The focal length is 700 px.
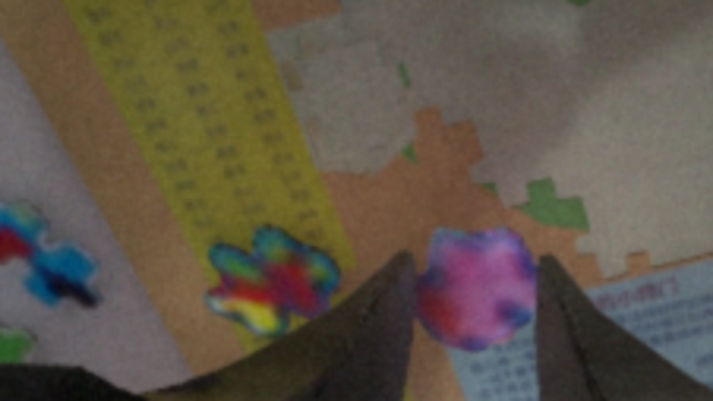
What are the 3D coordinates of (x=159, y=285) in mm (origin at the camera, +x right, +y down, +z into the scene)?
(-52, 24, 203)

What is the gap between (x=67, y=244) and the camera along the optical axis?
20.4 cm

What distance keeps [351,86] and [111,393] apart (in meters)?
0.138

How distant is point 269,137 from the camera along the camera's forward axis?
0.595 ft

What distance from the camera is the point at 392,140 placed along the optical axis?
0.176 meters

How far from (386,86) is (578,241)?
63 mm

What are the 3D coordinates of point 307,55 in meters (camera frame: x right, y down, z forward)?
(-0.010, -0.034, 0.173)

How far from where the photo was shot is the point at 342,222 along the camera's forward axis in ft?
0.613

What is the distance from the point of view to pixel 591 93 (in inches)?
6.45

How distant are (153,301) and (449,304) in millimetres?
92

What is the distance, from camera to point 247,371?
0.278ft

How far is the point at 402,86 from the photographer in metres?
0.170

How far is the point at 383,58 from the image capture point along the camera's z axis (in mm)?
170

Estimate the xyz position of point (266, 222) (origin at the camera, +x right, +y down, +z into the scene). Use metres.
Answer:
(-0.022, 0.006, 0.190)

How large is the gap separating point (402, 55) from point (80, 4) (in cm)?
7.3

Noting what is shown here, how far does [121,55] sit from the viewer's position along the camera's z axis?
180mm
